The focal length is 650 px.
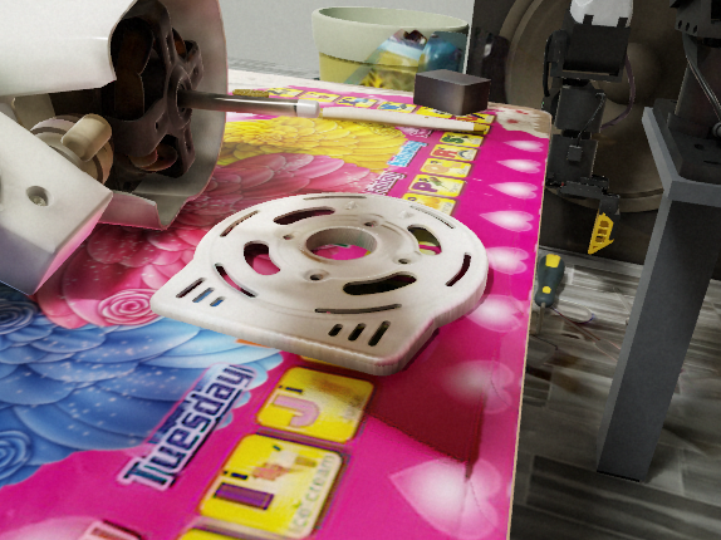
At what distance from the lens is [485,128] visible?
1.495ft

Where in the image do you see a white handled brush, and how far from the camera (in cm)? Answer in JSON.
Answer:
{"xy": [329, 112], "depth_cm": 46.3}

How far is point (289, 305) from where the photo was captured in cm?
22.7

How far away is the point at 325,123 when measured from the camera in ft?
1.514

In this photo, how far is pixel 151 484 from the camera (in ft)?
0.534

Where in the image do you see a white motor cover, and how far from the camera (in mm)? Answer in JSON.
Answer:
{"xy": [288, 289], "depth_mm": 236}

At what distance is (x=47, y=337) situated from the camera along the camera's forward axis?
0.708 ft

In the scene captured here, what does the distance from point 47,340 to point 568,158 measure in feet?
2.227

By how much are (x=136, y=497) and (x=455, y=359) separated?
0.340 ft

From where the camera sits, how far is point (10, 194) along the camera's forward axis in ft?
0.722

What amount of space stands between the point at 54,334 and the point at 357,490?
0.117 meters

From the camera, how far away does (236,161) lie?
37.9 centimetres

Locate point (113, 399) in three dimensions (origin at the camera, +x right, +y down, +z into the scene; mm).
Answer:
(-70, 37, 190)

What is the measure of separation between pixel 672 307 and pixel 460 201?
0.828 feet

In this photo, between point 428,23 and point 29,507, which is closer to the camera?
point 29,507

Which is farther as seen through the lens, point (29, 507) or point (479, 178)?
point (479, 178)

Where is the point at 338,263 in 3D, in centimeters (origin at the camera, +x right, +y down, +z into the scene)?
(-0.8, -0.3, 25.6)

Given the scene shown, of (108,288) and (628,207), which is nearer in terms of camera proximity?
(108,288)

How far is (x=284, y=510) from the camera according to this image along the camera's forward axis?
15.7cm

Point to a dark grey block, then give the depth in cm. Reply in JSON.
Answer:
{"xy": [445, 82], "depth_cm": 50.2}
